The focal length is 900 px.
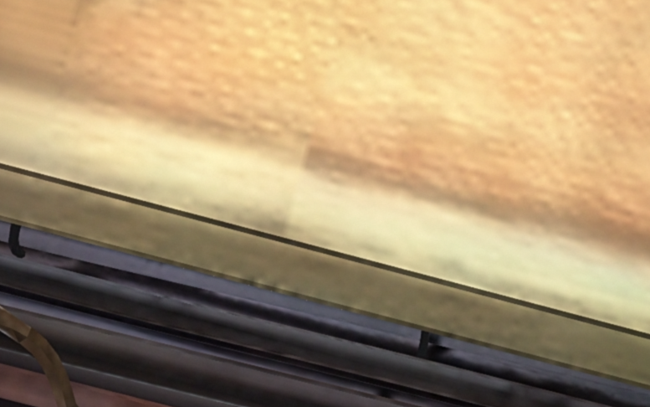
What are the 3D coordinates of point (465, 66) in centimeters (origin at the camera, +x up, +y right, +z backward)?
(1.2, 1.2, -8.0)

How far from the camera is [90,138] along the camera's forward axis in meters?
0.08

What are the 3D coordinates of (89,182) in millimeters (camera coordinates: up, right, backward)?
(2, -20, -78)

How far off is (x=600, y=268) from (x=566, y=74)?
1.7 centimetres

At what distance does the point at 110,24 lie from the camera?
79mm

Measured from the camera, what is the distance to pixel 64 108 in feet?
0.26

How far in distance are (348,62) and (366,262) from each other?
0.058 ft

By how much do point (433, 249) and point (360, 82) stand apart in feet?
0.05

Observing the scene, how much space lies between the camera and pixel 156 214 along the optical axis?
78 mm

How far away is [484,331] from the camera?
7.9 centimetres

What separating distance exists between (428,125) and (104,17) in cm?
3.0

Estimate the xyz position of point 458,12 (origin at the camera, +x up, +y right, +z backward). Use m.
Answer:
(0.017, 0.012, -0.081)

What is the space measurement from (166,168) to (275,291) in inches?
0.56

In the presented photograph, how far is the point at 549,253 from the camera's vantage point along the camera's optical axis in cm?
7.9

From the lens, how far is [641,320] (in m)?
0.08

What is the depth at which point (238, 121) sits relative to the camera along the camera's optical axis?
0.258 feet

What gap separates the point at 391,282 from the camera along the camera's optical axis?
0.259 ft
